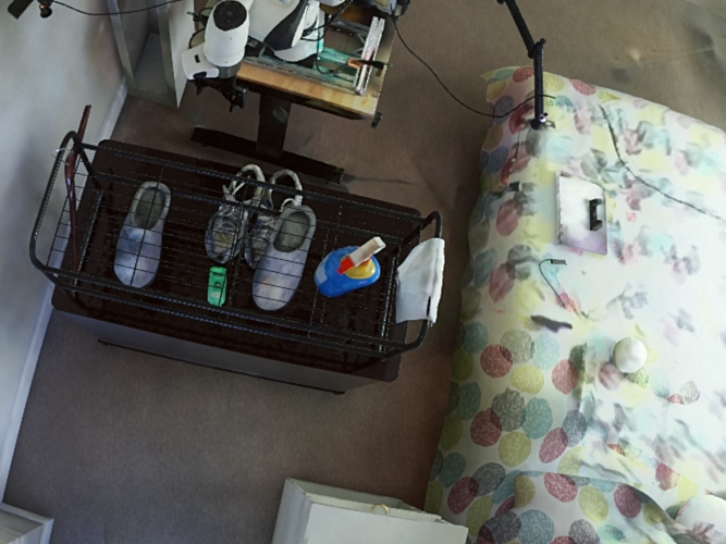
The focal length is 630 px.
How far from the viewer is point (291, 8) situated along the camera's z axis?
3.978 ft

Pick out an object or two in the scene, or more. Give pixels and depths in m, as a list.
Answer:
- black metal shoe rack (400, 349): 1.374 m
- white cloth (429, 260): 1.280 m

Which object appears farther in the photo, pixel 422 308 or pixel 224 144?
pixel 224 144

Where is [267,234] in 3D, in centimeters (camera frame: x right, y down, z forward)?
(-23.8, -9.3, 156.6)

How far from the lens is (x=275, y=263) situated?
1.397 meters

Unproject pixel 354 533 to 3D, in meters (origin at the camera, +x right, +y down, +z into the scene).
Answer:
(-0.014, 0.705, 1.613)

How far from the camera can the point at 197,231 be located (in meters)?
1.603

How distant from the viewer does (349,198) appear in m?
1.720

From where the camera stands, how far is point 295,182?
1.593 metres

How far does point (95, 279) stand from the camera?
120.5cm

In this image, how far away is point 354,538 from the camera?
1611mm

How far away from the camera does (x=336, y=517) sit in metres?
1.613

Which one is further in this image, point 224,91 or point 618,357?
point 618,357

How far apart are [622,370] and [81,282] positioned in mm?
1758

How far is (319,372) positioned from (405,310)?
516mm

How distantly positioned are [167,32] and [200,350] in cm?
108.1

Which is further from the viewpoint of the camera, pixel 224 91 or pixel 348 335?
pixel 224 91

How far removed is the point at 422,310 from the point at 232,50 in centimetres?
64.6
